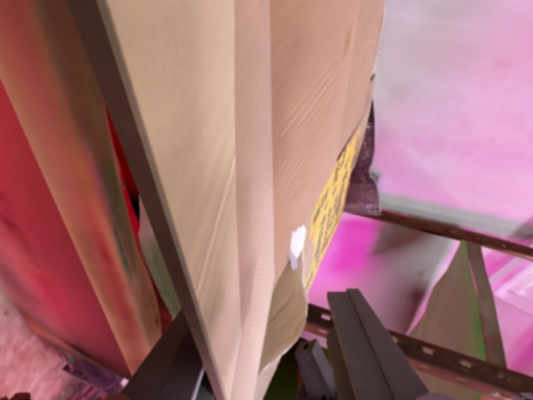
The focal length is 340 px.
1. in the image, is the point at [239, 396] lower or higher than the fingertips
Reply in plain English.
In the image, the point at [239, 396] appears lower than the fingertips.
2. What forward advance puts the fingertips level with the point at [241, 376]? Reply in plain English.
Around 0.8 centimeters to go.
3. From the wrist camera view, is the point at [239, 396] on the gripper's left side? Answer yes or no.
yes
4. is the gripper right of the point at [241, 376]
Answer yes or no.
yes
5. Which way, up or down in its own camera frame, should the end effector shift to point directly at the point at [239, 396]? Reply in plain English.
Down, in its own frame.
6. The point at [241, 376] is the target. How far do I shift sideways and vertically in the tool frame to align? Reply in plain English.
You'd move 1.5 centimeters left and 3.1 centimeters down.
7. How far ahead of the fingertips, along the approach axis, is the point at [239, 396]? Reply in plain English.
0.7 centimeters from the fingertips.
